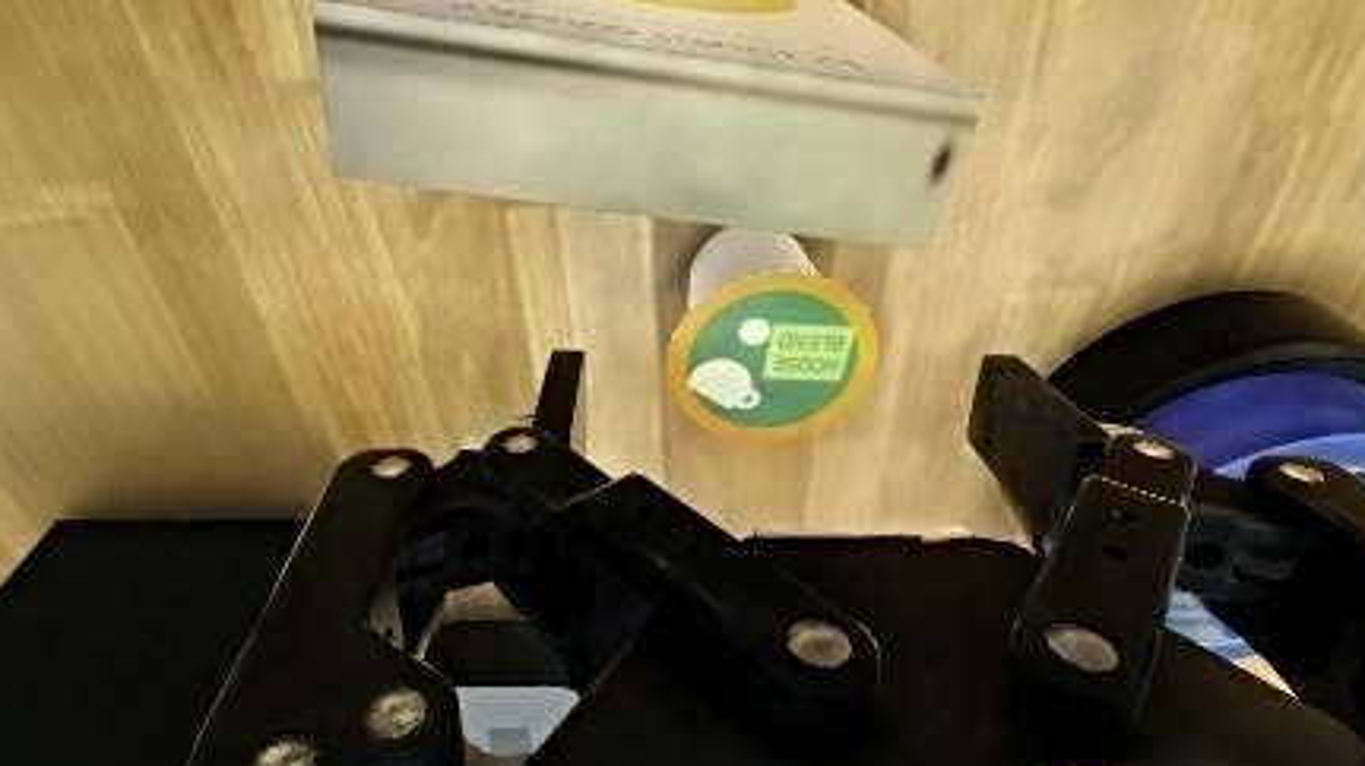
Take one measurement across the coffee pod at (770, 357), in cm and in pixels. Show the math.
Physical size ≈ 5.1 cm
Opposite edges: (748, 439), (801, 250)
Size in the image = √((801 − 748)² + (439 − 250)²) = 196 px
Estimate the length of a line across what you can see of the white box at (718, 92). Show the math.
Physical size ≈ 8.1 cm
Opposite edges: (317, 41), (975, 125)
Size in the image = √((975 − 317)² + (125 − 41)²) = 663 px
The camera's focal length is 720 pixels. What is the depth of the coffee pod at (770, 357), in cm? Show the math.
Distance from the camera = focal length × physical size ÷ size in the image = 720 × 5.1 ÷ 196 = 18.7 cm
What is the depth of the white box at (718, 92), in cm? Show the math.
Distance from the camera = focal length × physical size ÷ size in the image = 720 × 8.1 ÷ 663 = 8.8 cm
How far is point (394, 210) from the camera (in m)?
0.20
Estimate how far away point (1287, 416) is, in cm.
18.6
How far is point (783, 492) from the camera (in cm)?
26.8
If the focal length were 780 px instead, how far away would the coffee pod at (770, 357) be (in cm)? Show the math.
Distance from the camera = focal length × physical size ÷ size in the image = 780 × 5.1 ÷ 196 = 20.3 cm
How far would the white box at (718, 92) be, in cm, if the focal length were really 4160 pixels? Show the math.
Distance from the camera = focal length × physical size ÷ size in the image = 4160 × 8.1 ÷ 663 = 50.8 cm
